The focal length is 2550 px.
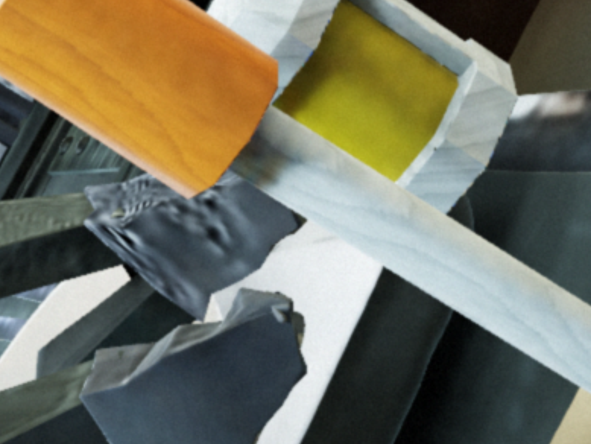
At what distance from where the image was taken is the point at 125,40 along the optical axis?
1.050 ft

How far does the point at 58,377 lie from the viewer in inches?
14.67

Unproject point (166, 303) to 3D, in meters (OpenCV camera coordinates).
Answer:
(-0.022, 0.014, 0.424)

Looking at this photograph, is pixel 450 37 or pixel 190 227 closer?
pixel 450 37

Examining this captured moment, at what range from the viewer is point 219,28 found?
0.33 m

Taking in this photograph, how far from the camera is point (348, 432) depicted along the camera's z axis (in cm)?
55.4

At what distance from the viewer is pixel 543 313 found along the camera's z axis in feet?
1.14

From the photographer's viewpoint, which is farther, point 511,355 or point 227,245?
point 511,355

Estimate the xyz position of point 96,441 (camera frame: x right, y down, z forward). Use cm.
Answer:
(-2.9, 3.2, 36.7)

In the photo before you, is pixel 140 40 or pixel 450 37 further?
pixel 450 37

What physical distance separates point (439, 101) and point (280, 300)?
38 millimetres

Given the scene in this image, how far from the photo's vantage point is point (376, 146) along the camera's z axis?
37.4 centimetres

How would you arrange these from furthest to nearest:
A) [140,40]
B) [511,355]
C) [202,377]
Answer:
[511,355] → [202,377] → [140,40]

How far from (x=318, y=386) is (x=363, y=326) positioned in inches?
0.70

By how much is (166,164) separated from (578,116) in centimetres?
27.8

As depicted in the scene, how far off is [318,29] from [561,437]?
124 mm

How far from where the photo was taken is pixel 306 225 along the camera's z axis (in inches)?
24.30

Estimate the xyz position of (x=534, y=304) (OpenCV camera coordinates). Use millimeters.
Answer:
(32, 11, 347)

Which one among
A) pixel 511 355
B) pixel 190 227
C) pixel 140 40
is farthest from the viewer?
pixel 511 355

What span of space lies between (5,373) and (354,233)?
0.33m

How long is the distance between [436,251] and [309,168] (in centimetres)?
2.2

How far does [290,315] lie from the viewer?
371 mm

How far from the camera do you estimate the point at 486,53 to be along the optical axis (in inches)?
15.11
